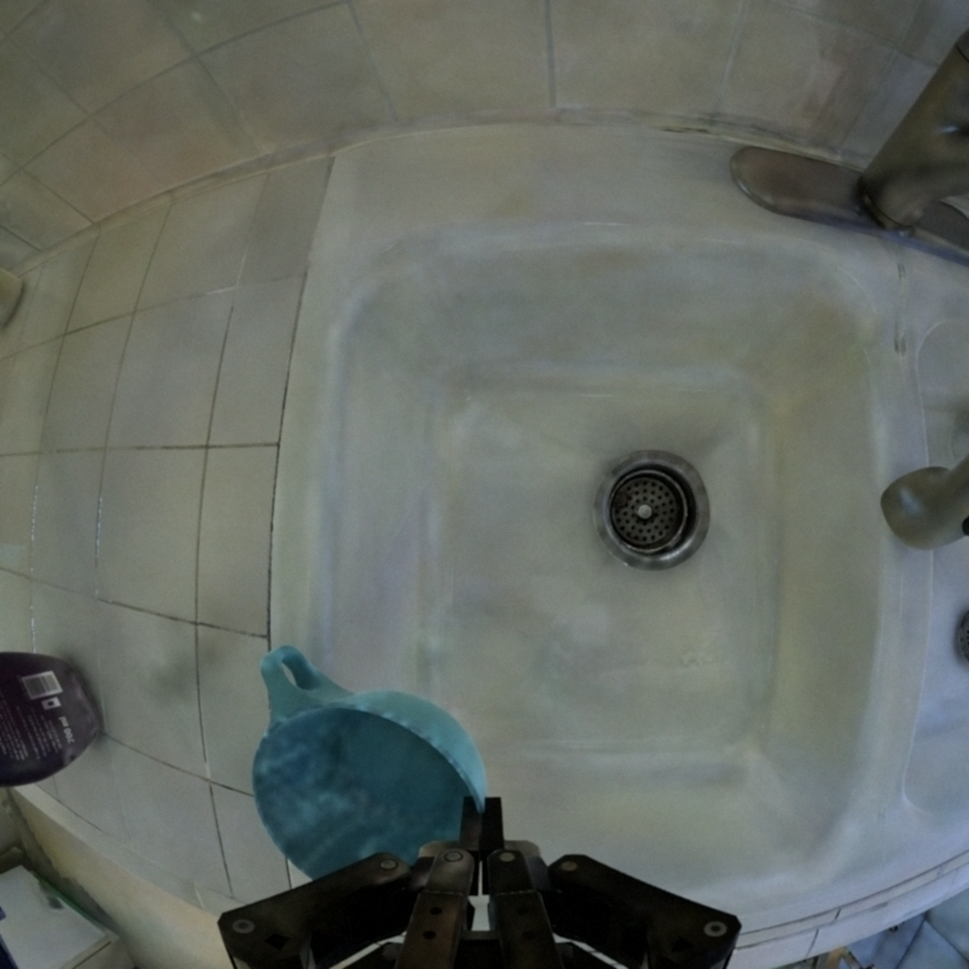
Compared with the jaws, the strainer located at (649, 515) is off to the right.
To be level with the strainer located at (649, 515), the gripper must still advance 30cm.
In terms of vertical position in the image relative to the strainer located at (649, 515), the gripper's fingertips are further down.
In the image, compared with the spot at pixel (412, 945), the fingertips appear higher.
